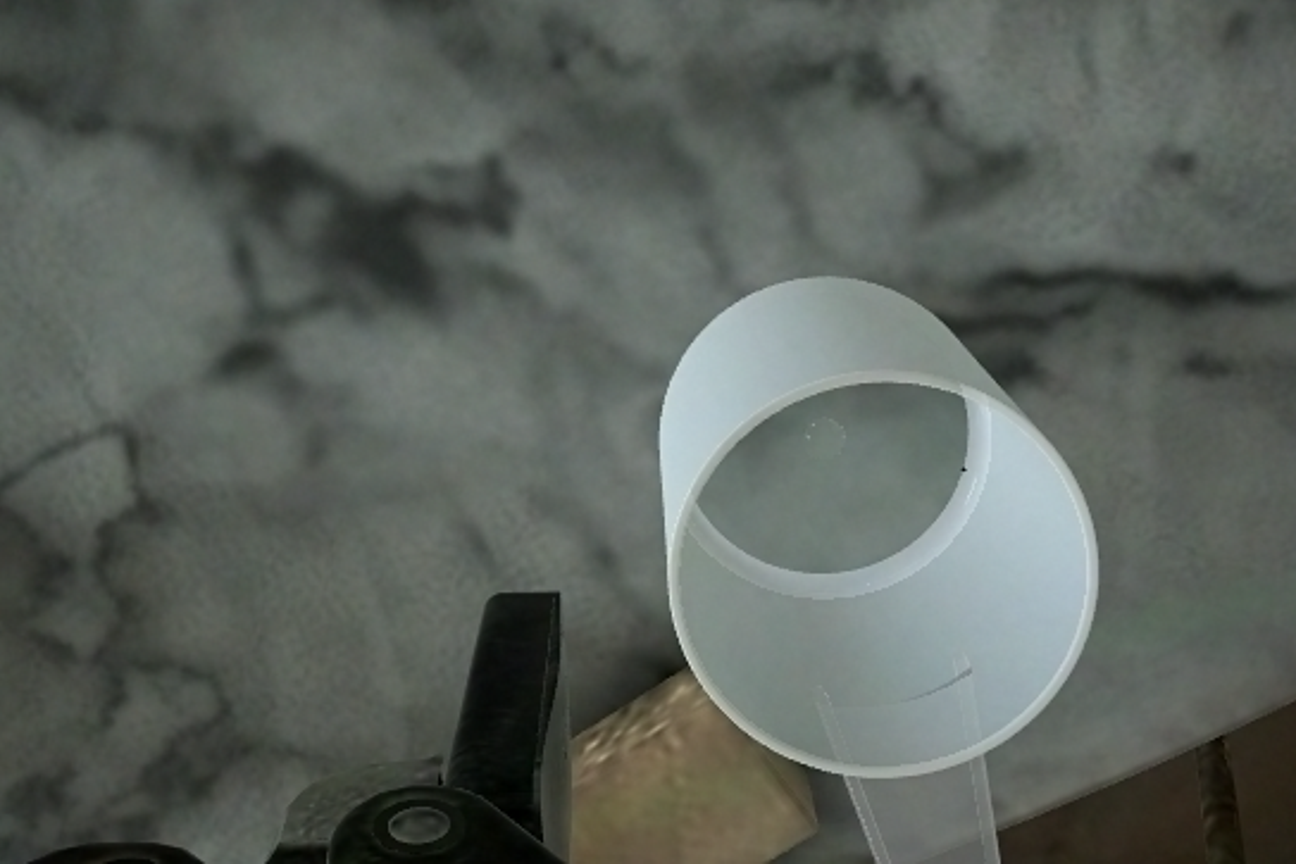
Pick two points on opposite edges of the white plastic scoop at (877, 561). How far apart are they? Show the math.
Real size ≈ 6.0 cm
Edge pixels: (679, 363), (1033, 717)
Size in pixels = √((1033 - 679)² + (717 - 363)²) = 501 px
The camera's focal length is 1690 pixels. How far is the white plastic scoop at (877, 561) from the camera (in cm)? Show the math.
Depth = focal length × real size / size in pixels = 1690 × 6.0 / 501 = 20.2 cm
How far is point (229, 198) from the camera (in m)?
0.216
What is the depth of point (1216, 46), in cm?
21.4
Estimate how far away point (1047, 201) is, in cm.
21.9
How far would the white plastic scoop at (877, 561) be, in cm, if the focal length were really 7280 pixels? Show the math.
Depth = focal length × real size / size in pixels = 7280 × 6.0 / 501 = 87.2 cm
